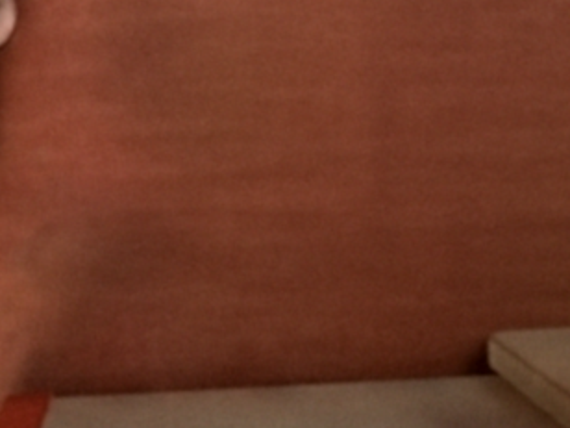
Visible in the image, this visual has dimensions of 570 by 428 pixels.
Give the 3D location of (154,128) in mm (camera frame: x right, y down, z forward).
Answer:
(-25, -16, 252)

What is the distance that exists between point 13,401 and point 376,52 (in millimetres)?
95

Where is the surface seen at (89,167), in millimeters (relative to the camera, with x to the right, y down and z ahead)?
(-37, -9, 252)

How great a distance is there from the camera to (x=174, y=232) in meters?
0.25

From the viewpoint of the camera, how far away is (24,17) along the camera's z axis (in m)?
0.25

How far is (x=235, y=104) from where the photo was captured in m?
0.25

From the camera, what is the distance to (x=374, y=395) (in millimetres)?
243

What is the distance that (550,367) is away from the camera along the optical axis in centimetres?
22.6

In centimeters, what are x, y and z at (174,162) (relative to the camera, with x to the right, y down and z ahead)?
(-2.1, -1.0, 25.3)

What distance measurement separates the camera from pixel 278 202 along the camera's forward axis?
25.6 centimetres

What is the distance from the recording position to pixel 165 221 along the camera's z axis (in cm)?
25.4

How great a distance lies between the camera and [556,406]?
21.4 cm

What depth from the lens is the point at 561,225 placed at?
26.1 centimetres

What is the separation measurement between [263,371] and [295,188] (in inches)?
1.42
